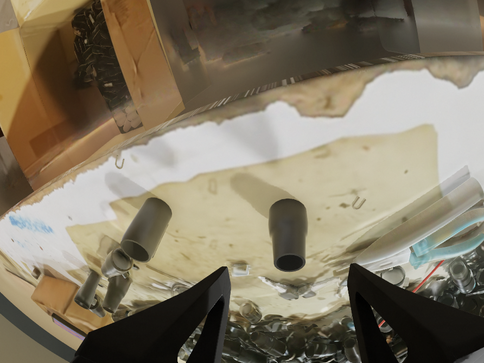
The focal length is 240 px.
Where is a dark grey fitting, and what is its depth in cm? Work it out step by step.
Location: (290, 227)
Edge pixels: (269, 235), (307, 235)
Span in the image = 307 - 269 = 38 px
Actual span: about 2.3 cm
Distance = focal length * actual span / span in the image = 240 * 2.3 / 38 = 14.5 cm
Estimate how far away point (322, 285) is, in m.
0.21
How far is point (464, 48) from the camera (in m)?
0.29
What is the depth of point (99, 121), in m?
0.55
